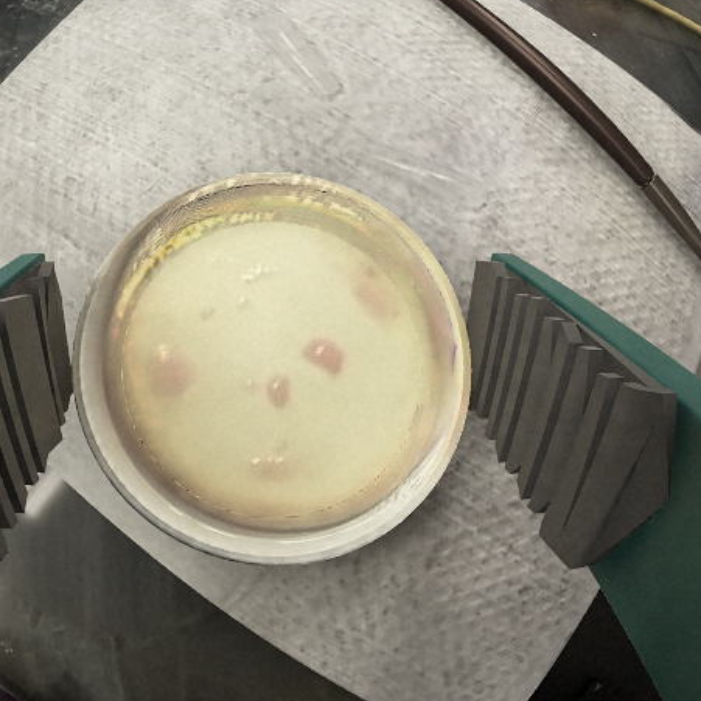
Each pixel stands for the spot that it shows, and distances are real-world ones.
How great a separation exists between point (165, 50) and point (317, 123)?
0.049m

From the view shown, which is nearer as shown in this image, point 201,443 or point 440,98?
point 201,443

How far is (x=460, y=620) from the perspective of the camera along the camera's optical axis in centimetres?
10.4

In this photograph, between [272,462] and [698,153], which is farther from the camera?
[698,153]

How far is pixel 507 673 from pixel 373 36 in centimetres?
17.2

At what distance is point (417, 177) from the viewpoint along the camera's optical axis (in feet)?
0.401

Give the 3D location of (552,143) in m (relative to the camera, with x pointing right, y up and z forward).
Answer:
(0.059, 0.058, 0.132)

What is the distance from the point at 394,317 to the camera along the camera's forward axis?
0.292ft

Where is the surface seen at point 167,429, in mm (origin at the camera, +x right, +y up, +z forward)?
(-29, -13, 79)

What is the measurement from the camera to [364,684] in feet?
0.321

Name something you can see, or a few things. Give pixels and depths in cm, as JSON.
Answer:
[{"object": "brown handled brush", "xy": [571, 94], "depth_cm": 12.8}, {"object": "shallow round dish", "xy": [210, 355], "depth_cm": 8.2}]

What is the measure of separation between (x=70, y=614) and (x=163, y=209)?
0.089 meters

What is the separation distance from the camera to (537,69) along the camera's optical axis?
0.424ft

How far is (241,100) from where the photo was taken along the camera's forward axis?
0.389ft

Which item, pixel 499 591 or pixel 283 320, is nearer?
pixel 283 320

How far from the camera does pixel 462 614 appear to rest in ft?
0.341

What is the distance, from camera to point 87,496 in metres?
0.097

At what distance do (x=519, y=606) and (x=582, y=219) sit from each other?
0.327 feet
